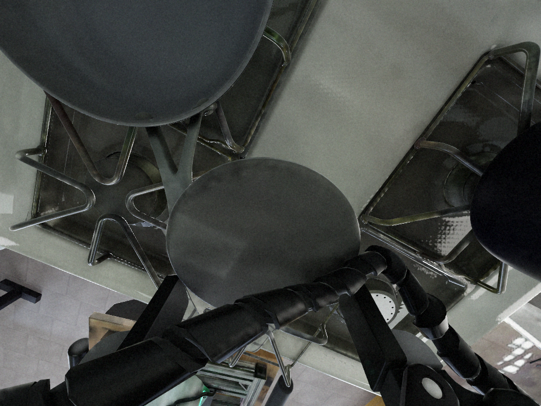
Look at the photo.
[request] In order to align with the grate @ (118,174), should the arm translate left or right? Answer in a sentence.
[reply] To center on the grate @ (118,174), the arm must translate left.
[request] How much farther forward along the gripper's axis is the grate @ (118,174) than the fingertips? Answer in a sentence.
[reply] The axial distance from the jaws to the grate @ (118,174) is 11.1 centimeters.
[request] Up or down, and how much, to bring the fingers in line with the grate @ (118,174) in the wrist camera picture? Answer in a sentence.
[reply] In the end effector frame, the vertical misalignment between the approach axis and the grate @ (118,174) is 2.7 centimeters up.
